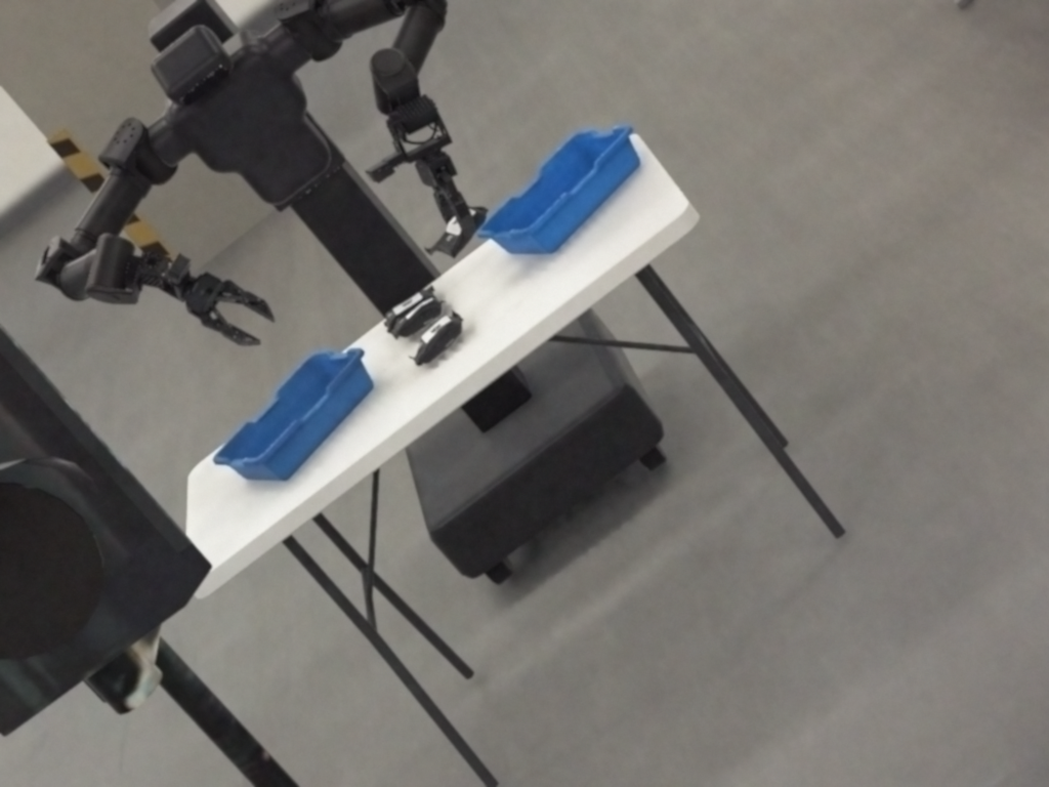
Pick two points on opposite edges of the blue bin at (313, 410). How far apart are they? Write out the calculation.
True span ≈ 35.1 cm
Opposite edges: (241, 477), (363, 349)
Span in the image = √((363 - 241)² + (477 - 349)²) = 177 px
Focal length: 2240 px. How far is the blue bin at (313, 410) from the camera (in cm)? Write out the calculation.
Distance = focal length · true span / span in the image = 2240 · 35.1 / 177 = 444.2 cm
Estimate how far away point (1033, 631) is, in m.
3.742
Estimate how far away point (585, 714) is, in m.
4.486
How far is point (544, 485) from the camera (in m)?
5.022
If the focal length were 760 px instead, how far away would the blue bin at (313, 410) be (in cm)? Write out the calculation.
Distance = focal length · true span / span in the image = 760 · 35.1 / 177 = 150.7 cm
